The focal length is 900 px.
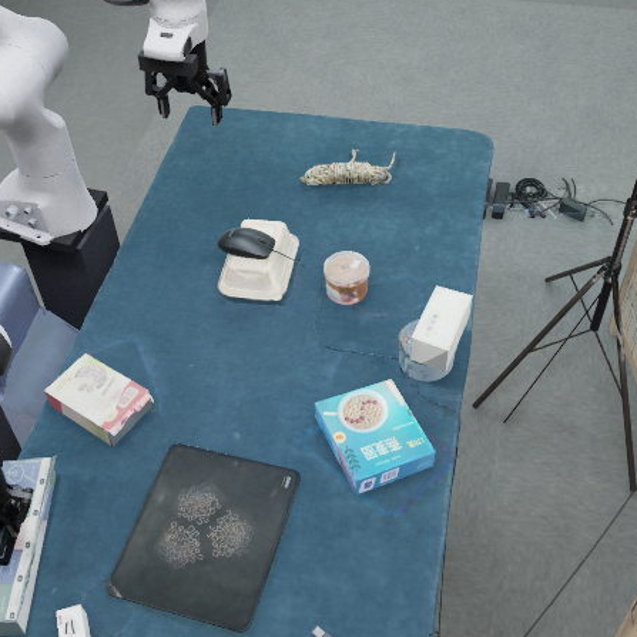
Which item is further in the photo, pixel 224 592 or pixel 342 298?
pixel 342 298

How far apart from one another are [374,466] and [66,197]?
83.8 centimetres

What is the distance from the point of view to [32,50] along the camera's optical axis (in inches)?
62.84

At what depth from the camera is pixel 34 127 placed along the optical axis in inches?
64.30

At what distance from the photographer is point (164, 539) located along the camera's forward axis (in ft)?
4.496

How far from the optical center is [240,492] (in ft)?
4.672

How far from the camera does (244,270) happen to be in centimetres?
167.9

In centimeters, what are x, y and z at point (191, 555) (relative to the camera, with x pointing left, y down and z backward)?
(19.2, 35.8, -135.1)

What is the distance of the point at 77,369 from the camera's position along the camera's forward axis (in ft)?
5.083

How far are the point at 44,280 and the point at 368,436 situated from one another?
87.3 centimetres

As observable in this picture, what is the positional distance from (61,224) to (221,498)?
0.709m

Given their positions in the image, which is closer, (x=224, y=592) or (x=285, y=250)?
(x=224, y=592)

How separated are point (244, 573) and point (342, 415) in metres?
0.304

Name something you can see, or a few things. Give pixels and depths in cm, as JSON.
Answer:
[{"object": "blue cereal box", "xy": [352, 421], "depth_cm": 146.5}, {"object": "black mouse", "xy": [234, 242], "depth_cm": 168.5}, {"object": "light stand", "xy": [612, 268], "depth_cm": 229.2}]

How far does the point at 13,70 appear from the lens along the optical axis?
1.553 metres

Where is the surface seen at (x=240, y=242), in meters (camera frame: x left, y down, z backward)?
(0.146, -0.140, -1.682)

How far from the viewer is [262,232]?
67.37 inches
